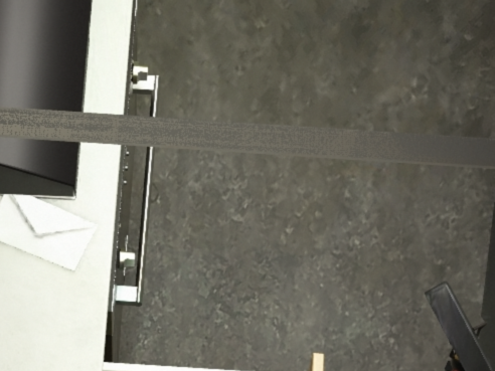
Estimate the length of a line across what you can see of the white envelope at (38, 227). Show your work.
Real span ≈ 9.2 cm
Endpoints: (28, 253), (49, 203)
Span in the image = sqrt((49 - 28)^2 + (253 - 203)^2) = 54 px
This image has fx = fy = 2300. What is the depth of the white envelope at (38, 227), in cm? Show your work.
Distance = focal length * real span / span in the image = 2300 * 9.2 / 54 = 391.9 cm
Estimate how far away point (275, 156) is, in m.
4.793
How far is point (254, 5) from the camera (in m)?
4.923
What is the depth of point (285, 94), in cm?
484.5
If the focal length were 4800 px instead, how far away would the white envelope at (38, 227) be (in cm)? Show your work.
Distance = focal length * real span / span in the image = 4800 * 9.2 / 54 = 817.8 cm
